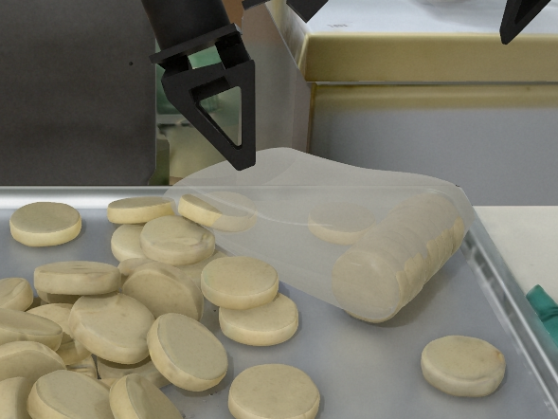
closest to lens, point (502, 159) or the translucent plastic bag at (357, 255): translucent plastic bag at (357, 255)
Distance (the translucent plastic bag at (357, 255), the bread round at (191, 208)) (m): 0.14
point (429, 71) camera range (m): 1.17
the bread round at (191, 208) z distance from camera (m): 0.70
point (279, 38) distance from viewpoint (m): 1.35
